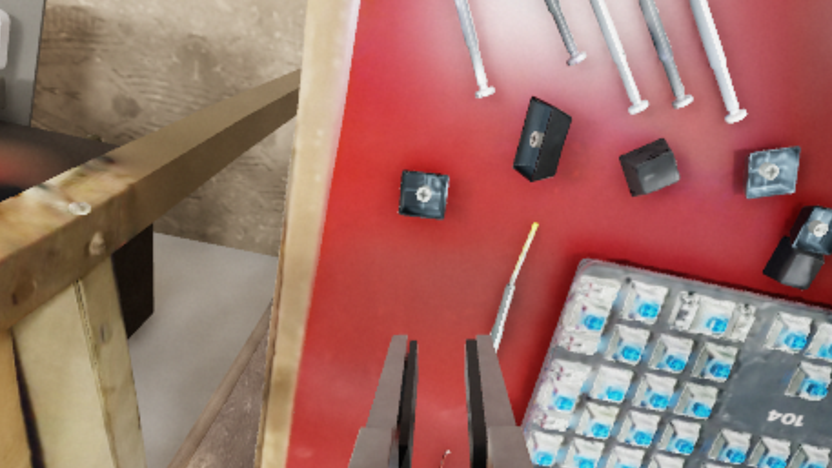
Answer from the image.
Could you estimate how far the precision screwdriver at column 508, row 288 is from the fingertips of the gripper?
Approx. 9.0cm.
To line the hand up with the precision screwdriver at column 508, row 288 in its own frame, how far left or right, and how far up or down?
Right by 2.8cm; down by 1.6cm.
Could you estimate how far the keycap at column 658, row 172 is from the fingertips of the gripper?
Approx. 11.6cm.
